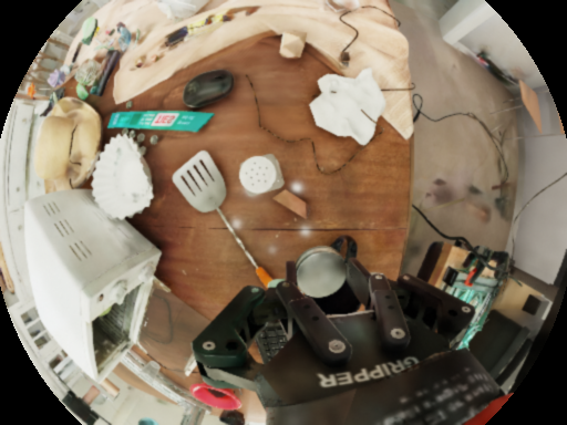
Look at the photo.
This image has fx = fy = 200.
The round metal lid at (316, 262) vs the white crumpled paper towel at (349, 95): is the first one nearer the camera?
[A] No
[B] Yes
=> B
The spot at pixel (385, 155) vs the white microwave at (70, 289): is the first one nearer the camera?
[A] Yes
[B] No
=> B
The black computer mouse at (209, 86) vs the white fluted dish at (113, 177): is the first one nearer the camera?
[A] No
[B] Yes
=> B
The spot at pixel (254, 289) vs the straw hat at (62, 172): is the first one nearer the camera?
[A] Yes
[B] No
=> A
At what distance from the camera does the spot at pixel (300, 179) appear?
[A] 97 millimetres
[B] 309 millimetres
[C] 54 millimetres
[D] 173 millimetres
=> B
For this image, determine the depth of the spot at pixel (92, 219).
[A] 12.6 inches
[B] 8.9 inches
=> B
